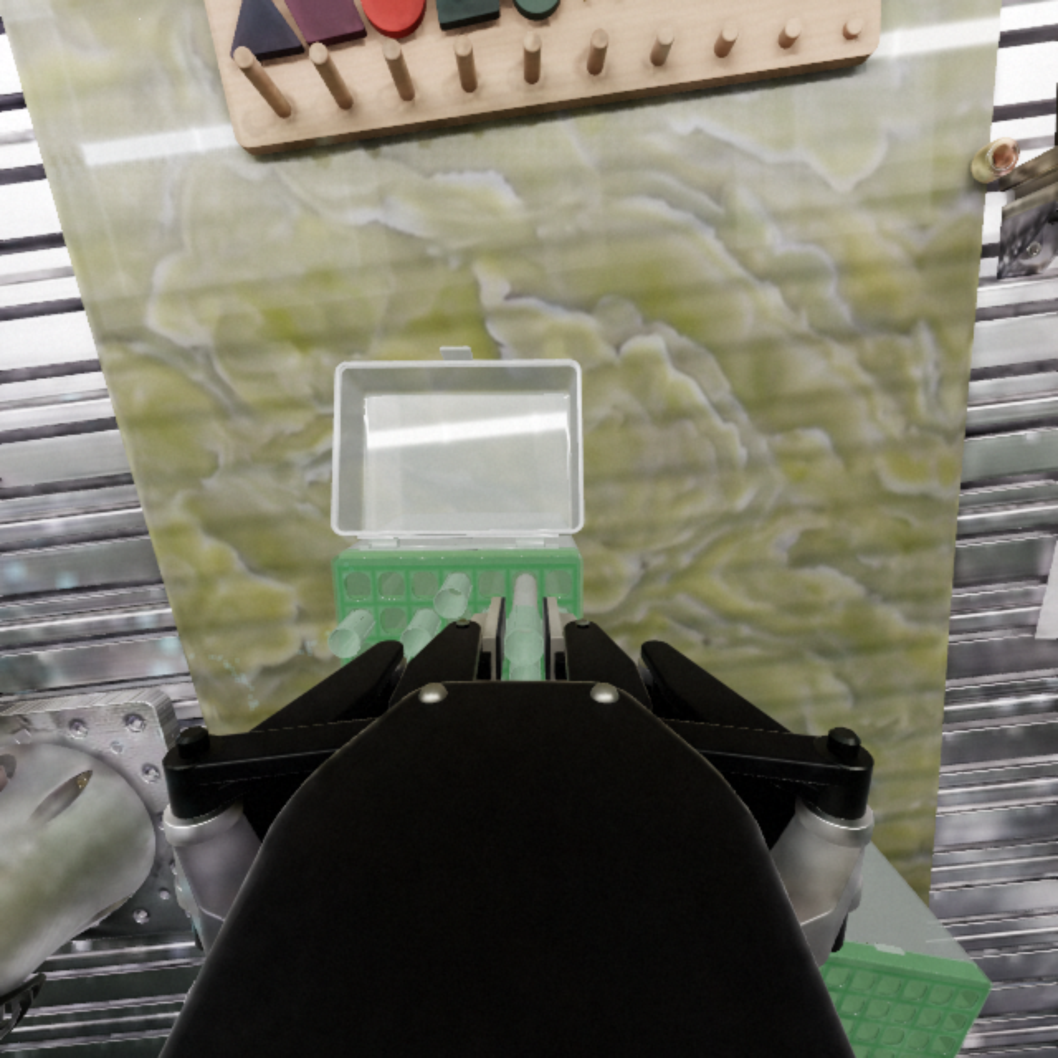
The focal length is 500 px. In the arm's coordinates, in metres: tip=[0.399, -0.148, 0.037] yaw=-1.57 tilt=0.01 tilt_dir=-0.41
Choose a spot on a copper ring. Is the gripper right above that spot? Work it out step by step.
Copper ring: pixel (1000, 152)
Going straight down, the gripper lands at: (524, 575)
Gap right in the image: about 0.303 m
Gap up in the image: about 0.244 m
Image right, in the arm's axes = (cos(yaw), sin(yaw)) = (cos(-1.57), sin(-1.57)) = (0.001, -1.000)
Image up, in the arm's axes = (-sin(yaw), cos(yaw)) = (1.000, 0.001)
Move = gap right * image right + gap up * image up = 0.303 * (0.001, -1.000) + 0.244 * (1.000, 0.001) = (0.244, -0.303) m
Goal = tip + move = (0.399, -0.148) + (0.244, -0.303) = (0.643, -0.451) m
Length of the move = sqrt(0.244^2 + (-0.303)^2) = 0.389 m
Lined up (within 0.02 m)? 0.389 >= 0.02, so no
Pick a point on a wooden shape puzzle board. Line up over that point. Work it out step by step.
Wooden shape puzzle board: pixel (495, 63)
Going straight down, the gripper lands at: (524, 575)
Gap right in the image: about -0.019 m
Gap up in the image: about 0.287 m
Image right, in the arm's axes = (cos(yaw), sin(yaw)) = (cos(-1.57), sin(-1.57)) = (0.001, -1.000)
Image up, in the arm's axes = (-sin(yaw), cos(yaw)) = (1.000, 0.001)
Move = gap right * image right + gap up * image up = -0.019 * (0.001, -1.000) + 0.287 * (1.000, 0.001) = (0.287, 0.019) m
Goal = tip + move = (0.399, -0.148) + (0.287, 0.019) = (0.686, -0.129) m
Length of the move = sqrt(0.287^2 + 0.019^2) = 0.288 m
Lined up already (within 0.02 m)? 0.288 >= 0.02, so no
